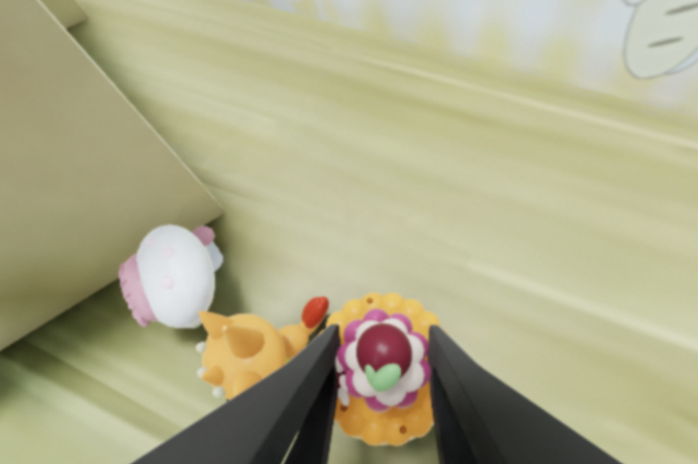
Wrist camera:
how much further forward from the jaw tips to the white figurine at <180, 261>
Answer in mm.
28 millimeters
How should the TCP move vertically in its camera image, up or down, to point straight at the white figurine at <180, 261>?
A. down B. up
B
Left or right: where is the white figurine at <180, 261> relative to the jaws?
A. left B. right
A
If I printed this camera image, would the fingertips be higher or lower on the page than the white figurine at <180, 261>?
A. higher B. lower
B
